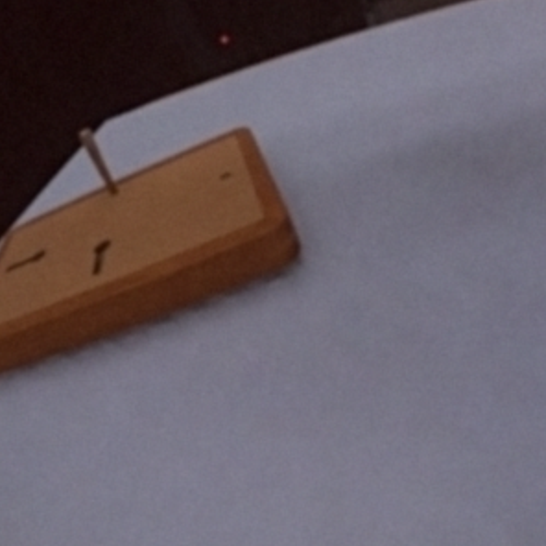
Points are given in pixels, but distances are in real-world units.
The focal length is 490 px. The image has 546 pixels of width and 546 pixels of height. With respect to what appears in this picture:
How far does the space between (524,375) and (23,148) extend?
1472 mm

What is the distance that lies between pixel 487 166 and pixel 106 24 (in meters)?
1.318

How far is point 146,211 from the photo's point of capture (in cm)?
23.3

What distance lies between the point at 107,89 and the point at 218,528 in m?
1.446

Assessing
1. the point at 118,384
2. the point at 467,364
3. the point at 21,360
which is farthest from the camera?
the point at 21,360

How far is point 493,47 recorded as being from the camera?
11.53 inches

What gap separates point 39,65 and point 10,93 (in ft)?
0.505

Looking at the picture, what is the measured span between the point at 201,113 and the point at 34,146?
1166mm

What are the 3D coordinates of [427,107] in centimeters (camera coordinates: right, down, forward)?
(9.0, -9.3, 25.9)

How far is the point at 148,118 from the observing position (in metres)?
0.454

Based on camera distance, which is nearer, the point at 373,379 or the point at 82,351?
the point at 373,379

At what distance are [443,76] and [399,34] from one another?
0.132m

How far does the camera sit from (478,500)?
102 mm

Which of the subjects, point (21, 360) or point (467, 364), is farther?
point (21, 360)

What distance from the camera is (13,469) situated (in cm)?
15.7

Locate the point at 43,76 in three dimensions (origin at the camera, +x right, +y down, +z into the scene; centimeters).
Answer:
(-65.6, -53.1, 118.0)

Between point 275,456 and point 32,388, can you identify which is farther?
point 32,388

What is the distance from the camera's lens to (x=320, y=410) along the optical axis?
0.141 meters

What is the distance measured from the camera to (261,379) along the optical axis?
15.8 cm

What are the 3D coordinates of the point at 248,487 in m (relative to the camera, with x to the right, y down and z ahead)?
(-0.007, 0.061, 0.128)

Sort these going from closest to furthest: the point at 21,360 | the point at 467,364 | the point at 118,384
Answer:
the point at 467,364 → the point at 118,384 → the point at 21,360

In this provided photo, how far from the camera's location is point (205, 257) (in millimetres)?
183

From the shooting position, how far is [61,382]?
0.189 metres
